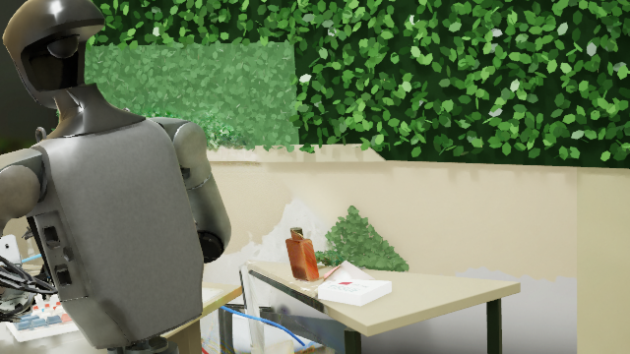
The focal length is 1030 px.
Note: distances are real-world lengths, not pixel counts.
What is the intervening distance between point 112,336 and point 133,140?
0.262 metres

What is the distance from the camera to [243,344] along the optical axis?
2.143 meters

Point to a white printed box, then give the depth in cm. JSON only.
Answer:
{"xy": [357, 290], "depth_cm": 174.8}

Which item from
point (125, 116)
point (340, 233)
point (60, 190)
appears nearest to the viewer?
point (60, 190)

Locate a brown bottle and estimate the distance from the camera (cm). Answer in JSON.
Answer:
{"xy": [303, 265], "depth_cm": 186.6}

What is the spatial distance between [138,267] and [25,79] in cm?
30.1

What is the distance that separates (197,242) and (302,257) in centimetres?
45.4

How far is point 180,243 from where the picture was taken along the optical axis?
4.604 feet

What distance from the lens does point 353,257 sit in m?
1.968

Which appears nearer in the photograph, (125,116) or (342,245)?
(125,116)

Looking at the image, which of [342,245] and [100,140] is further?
[342,245]

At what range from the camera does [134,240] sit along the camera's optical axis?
134.7 centimetres

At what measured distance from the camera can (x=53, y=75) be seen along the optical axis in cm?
144.2

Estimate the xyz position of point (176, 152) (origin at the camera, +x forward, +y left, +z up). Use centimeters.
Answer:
(147.5, 19.9, 3.5)

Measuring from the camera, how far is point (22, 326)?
5.296 ft

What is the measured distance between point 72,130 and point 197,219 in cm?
30.6

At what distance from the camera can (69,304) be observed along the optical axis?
1356 mm

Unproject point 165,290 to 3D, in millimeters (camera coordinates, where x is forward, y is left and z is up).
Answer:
(1375, 200, -152)

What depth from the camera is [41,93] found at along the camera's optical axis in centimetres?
139.0
